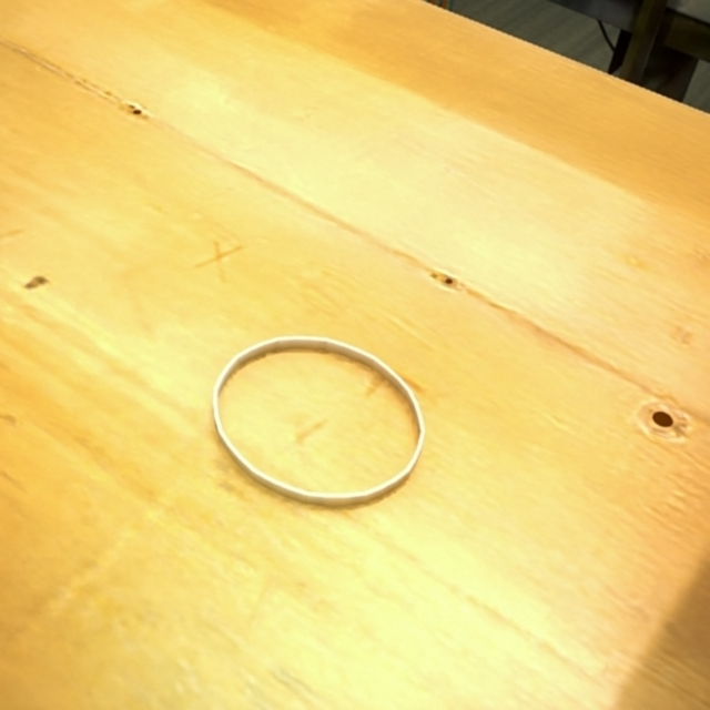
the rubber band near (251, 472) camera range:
19 cm
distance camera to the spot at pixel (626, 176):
28 cm
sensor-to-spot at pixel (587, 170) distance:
28 cm
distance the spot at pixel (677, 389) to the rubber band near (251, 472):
11 cm
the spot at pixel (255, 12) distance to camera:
34 cm
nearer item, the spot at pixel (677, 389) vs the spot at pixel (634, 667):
the spot at pixel (634, 667)
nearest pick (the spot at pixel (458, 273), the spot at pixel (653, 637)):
the spot at pixel (653, 637)
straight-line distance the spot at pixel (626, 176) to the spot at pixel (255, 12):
17 cm
